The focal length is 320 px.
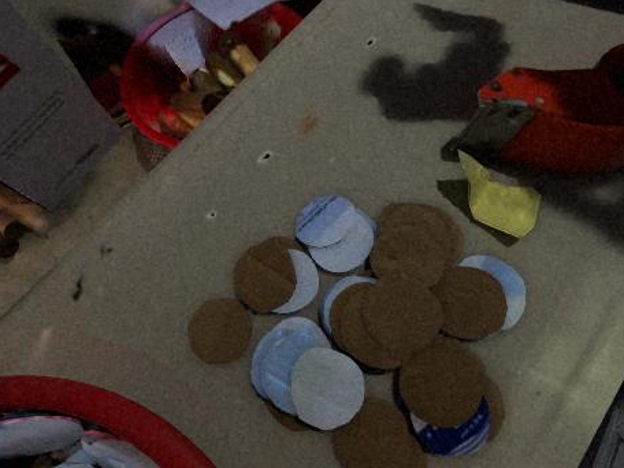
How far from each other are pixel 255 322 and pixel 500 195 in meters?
0.229

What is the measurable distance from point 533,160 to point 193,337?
1.036ft

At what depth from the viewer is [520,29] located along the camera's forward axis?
1.179ft

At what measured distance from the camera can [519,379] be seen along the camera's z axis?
240 mm

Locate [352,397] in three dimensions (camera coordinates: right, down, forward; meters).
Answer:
(0.026, 0.112, 0.218)

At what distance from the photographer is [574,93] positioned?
0.261 metres

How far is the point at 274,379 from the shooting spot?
8.67 inches

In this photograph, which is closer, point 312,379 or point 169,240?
point 312,379

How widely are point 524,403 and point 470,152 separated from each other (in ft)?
0.665

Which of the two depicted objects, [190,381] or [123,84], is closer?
[190,381]

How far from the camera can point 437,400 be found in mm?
221

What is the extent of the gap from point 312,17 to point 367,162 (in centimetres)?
19.3

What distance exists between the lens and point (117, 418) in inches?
5.37

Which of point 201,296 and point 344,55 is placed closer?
point 201,296

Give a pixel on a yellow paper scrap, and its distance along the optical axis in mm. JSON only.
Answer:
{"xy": [489, 210], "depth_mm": 282}

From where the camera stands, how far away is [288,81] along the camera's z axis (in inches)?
13.27

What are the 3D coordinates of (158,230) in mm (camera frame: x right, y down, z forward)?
(-140, -3, 277)

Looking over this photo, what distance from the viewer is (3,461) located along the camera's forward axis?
0.168 metres

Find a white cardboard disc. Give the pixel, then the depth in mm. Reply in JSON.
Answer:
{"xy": [319, 371], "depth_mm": 221}
